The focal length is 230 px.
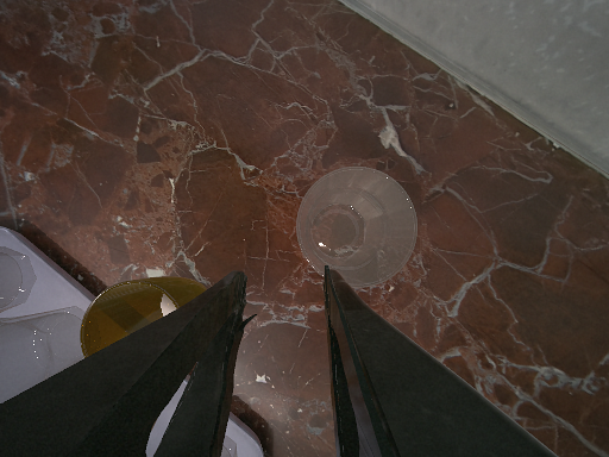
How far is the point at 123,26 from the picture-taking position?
0.255m

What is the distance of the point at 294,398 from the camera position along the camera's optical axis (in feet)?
0.775

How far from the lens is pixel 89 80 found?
251mm

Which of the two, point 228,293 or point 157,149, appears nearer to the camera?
point 228,293

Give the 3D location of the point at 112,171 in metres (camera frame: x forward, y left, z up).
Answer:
(0.246, 0.208, 0.061)

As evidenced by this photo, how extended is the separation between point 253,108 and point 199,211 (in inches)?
5.03

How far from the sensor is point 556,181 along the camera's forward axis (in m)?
0.252

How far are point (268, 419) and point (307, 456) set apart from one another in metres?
0.055

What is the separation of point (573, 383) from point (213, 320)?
38.6 cm

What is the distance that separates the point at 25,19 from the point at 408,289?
0.518 metres

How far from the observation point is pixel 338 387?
0.069m

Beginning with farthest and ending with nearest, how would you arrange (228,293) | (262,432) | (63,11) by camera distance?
(63,11), (262,432), (228,293)

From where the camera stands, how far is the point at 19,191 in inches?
9.58

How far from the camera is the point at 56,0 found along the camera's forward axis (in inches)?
10.05

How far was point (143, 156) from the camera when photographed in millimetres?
247

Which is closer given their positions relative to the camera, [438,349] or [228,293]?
[228,293]

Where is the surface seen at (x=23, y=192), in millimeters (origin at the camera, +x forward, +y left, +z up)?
(243, 301, 39)
